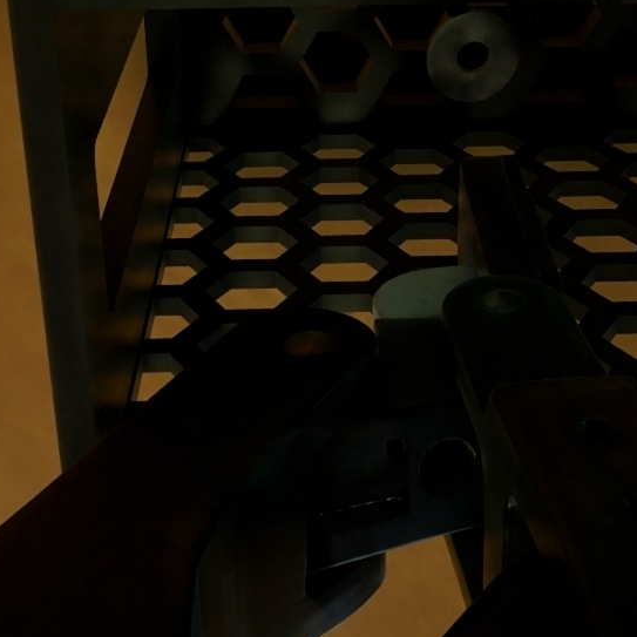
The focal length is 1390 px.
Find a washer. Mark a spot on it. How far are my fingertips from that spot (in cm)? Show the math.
Where the fingertips would meet: at (600, 223), depth: about 17.6 cm
Washer: at (442, 66), depth: about 28.2 cm
Forward = object depth - fingertip depth = 28.2 - 17.6 = 10.6 cm
Right of the fingertips: about -1.1 cm
Down from the fingertips: about -3.2 cm
Straight-line distance = sqrt(forward^2 + right^2 + down^2) = sqrt(10.6^2 + (-1.1)^2 + (-3.2)^2) = 11.1 cm
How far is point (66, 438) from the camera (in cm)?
17.0
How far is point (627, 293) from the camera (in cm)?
31.5
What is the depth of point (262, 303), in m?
0.315
